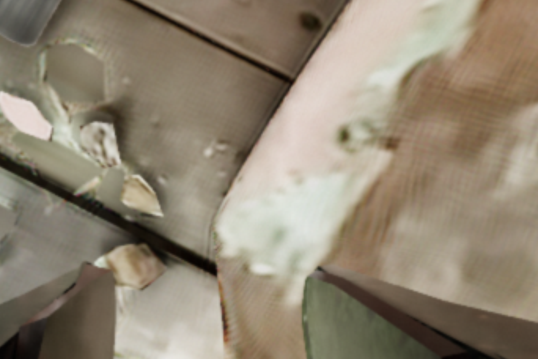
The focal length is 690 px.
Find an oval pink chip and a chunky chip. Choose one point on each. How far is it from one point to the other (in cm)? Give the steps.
Oval pink chip: at (27, 118), depth ≈ 31.3 cm
Chunky chip: at (129, 260), depth ≈ 31.1 cm
Gap in the image plane ≈ 7.8 cm
Depth gap = 31.3 − 31.1 = 0.2 cm
Distance = √(gap in the image plane² + depth gap²) = √(7.8² + 0.2²) = 7.8 cm
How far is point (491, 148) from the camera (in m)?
0.15
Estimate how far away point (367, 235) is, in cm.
17.2
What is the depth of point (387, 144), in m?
0.19
